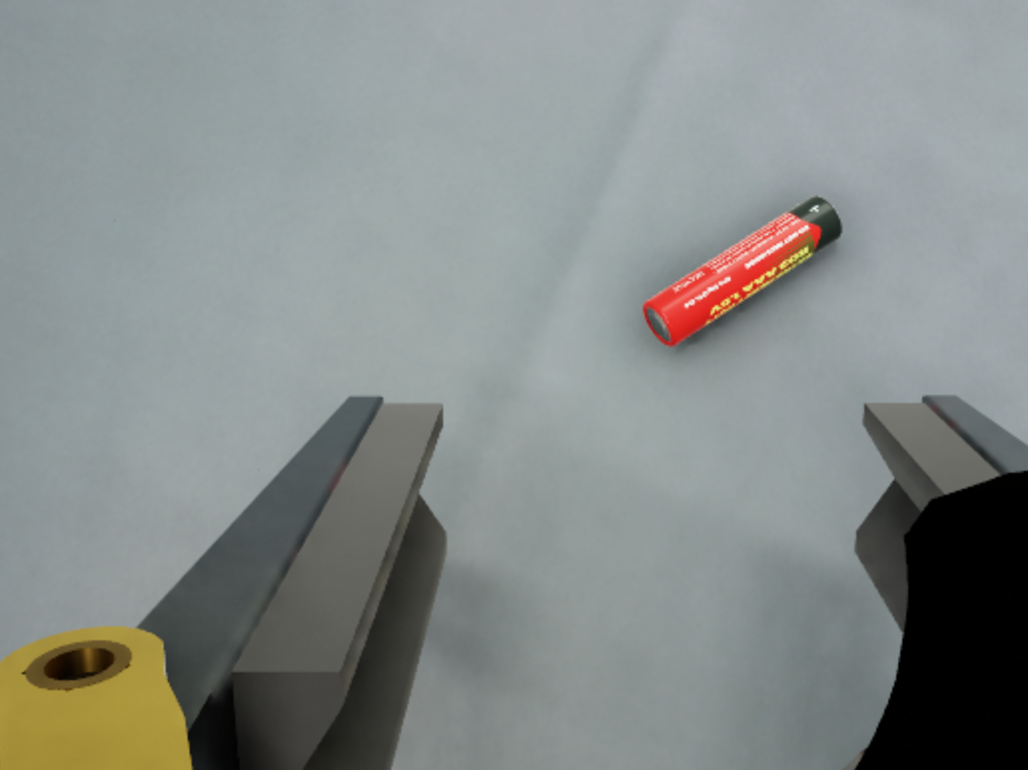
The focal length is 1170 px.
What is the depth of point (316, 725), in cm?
8.2
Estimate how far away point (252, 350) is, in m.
0.228
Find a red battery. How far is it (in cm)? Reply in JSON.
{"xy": [765, 256], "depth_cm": 22.9}
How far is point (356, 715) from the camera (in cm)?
10.0
